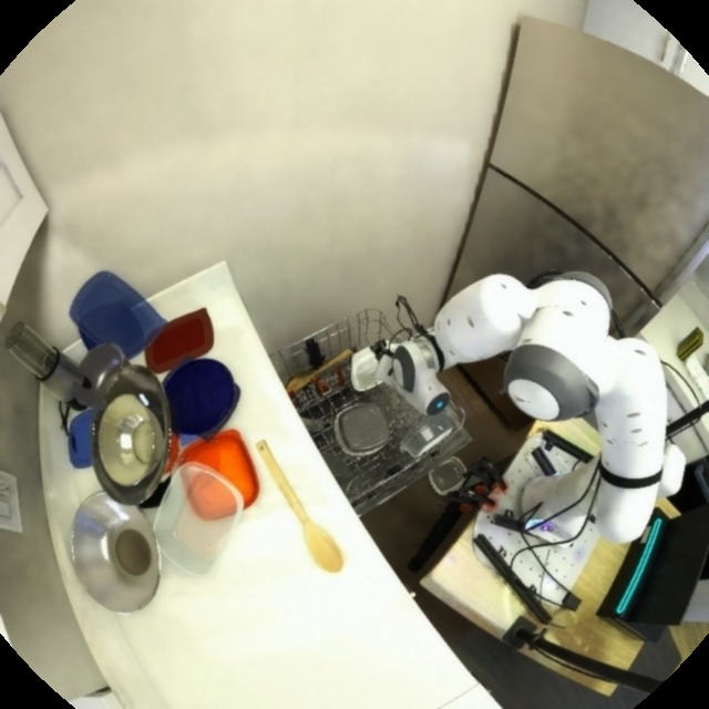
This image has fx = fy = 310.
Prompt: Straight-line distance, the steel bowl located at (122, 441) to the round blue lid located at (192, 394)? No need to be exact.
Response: I get 0.21 m.

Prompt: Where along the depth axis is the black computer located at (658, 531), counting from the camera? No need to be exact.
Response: 0.49 m from the camera.

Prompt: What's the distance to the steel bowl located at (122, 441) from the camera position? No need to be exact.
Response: The camera is 0.55 m from the steel bowl located at (122, 441).

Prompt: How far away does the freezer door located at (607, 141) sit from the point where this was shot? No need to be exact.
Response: 0.48 m, roughly.

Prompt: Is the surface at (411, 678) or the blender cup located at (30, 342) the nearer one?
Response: Pretty sure it's the surface at (411, 678).

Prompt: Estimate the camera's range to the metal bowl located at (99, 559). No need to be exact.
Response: Around 0.41 m.

